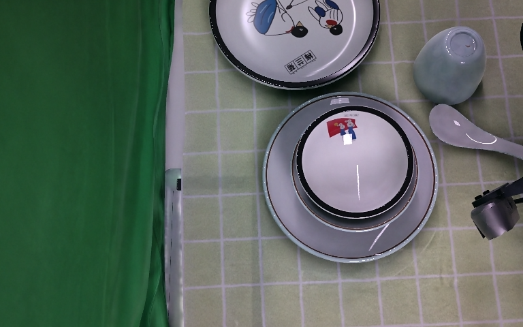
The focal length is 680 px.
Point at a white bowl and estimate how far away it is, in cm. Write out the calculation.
Position in the image: (342, 180)
Endpoints: (295, 162), (413, 162)
Apparent size = 413 - 295 = 118 px
Real size ~ 11.4 cm
Distance = focal length * real size / apparent size = 680 * 11.4 / 118 = 65.7 cm
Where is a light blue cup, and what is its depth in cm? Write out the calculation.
Position in the image: (445, 71)
Endpoints: (430, 100), (472, 29)
Apparent size = sqrt((472 - 430)**2 + (100 - 29)**2) = 82 px
Real size ~ 8.9 cm
Distance = focal length * real size / apparent size = 680 * 8.9 / 82 = 73.8 cm
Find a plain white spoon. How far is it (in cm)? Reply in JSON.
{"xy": [450, 119], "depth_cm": 72.1}
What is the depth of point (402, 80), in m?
0.744
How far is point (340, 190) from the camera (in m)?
0.686
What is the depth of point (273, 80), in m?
0.724
